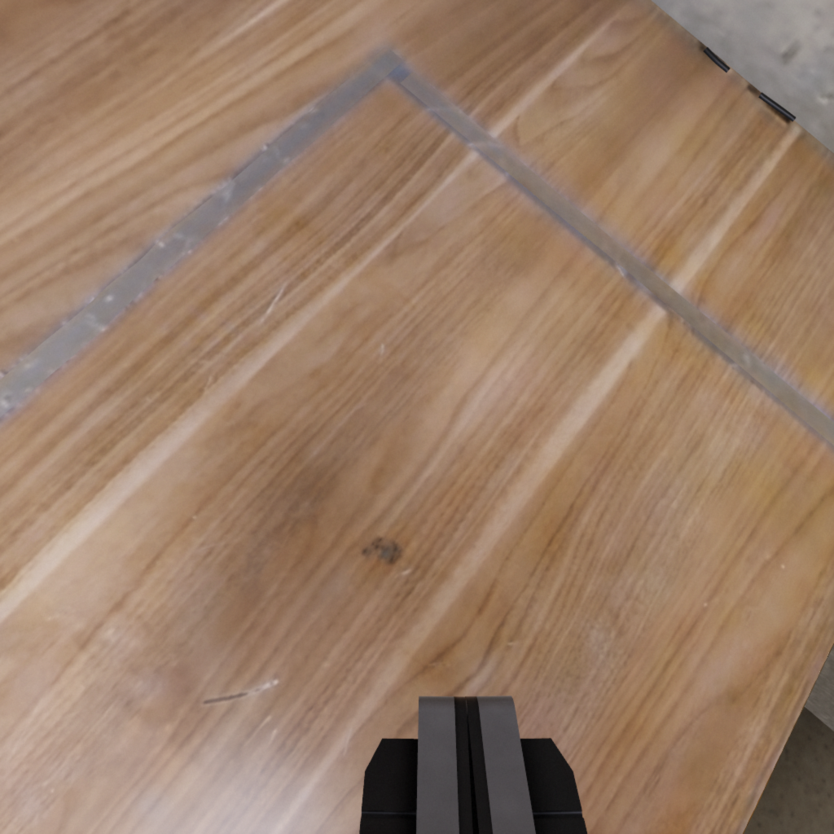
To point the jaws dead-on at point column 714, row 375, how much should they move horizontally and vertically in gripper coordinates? The sideways and vertical offset from the gripper's axis to point column 714, row 375 is 20.1 centimetres to the right and 11.5 centimetres down.
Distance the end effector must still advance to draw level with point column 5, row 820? I'd say 13.4 centimetres.
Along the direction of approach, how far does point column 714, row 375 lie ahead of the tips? That'd be 38.1 centimetres.
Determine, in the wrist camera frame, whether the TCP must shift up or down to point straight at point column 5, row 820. That's a move down.
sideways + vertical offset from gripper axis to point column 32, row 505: It's 20.8 centimetres to the left and 12.3 centimetres down in the gripper's frame.
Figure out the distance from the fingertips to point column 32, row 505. About 33.9 centimetres from point column 32, row 505.
